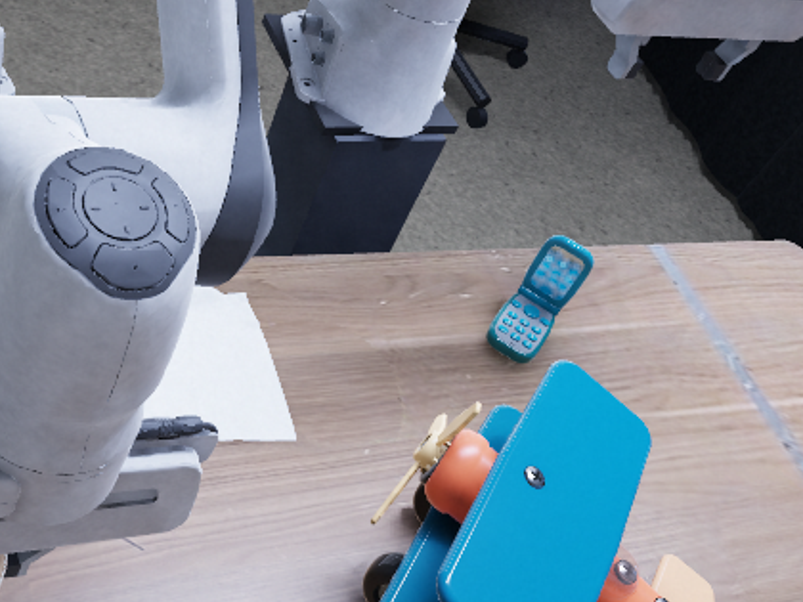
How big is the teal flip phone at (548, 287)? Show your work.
Physical size: about 12.2 cm
Edge pixels: (503, 355), (577, 244)
Apparent size = sqrt((577 - 503)^2 + (355 - 244)^2) = 133 px
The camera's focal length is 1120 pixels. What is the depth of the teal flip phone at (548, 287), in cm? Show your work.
Distance from the camera = focal length * physical size / apparent size = 1120 * 12.2 / 133 = 102.7 cm
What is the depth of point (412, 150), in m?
1.253
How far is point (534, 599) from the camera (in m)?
0.682
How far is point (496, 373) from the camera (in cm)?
102.1
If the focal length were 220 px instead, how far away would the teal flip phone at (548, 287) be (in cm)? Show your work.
Distance from the camera = focal length * physical size / apparent size = 220 * 12.2 / 133 = 20.2 cm
